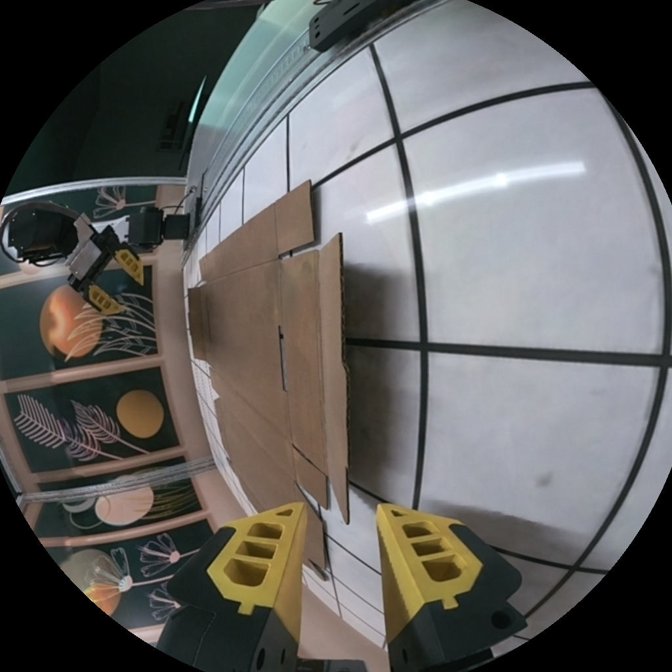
The distance from the camera to the brown unfolded cardboard box @ (243,283) is 24 cm.
The depth offset of the spot at (316,454) relative to the spot at (527,430) is 10 cm.
Measured in 3D, the distance from the spot at (258,439) to the brown unfolded cardboard box @ (243,283) is 18 cm.
The depth at the spot at (209,165) is 36 cm.
